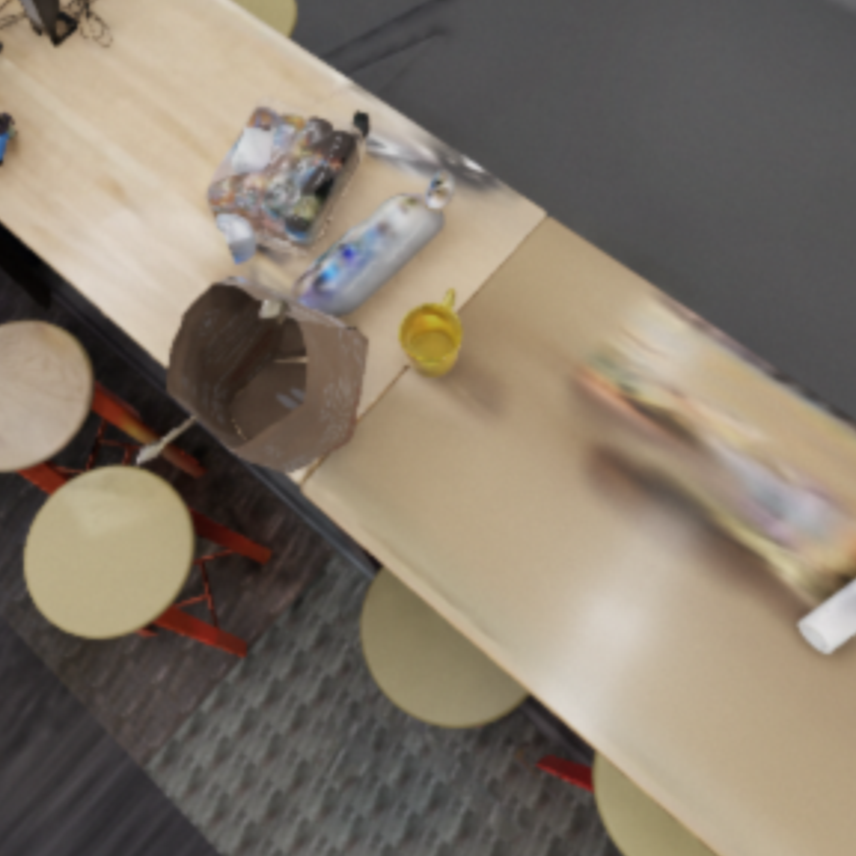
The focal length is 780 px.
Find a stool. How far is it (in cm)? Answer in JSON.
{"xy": [13, 399], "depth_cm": 160.6}
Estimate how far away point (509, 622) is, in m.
1.08
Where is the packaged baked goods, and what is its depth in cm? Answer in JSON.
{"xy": [292, 188], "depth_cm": 122.2}
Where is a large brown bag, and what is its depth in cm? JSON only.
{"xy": [295, 399], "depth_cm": 121.4}
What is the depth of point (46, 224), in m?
1.36
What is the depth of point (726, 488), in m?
1.11
